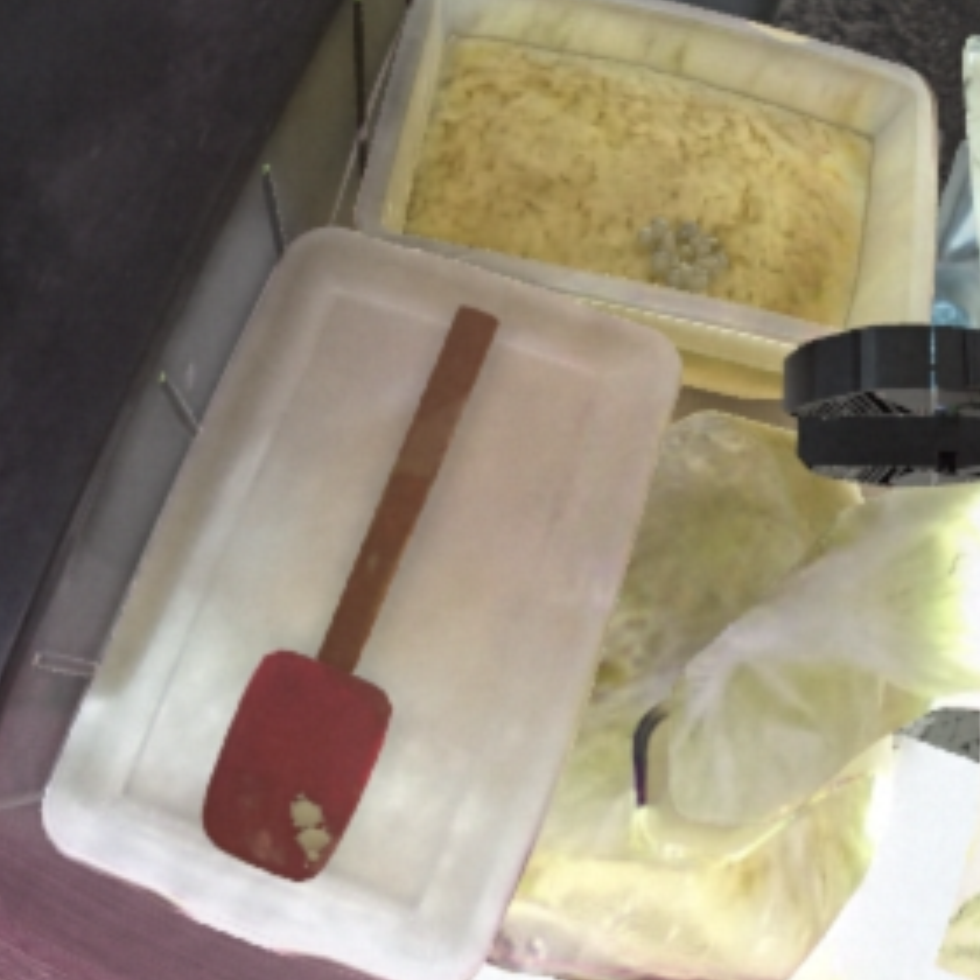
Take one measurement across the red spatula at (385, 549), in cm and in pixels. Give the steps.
True span ≈ 25.9 cm
Opposite edges: (251, 864), (488, 311)
Apparent span = √((488 - 251)² + (864 - 311)²) = 602 px
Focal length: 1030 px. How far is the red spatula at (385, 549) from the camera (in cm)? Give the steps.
Distance = focal length · true span / apparent span = 1030 · 25.9 / 602 = 44.3 cm
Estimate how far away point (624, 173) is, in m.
0.558
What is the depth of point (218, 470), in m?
0.451
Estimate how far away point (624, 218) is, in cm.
55.9
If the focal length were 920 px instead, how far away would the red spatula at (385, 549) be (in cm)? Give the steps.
Distance = focal length · true span / apparent span = 920 · 25.9 / 602 = 39.6 cm
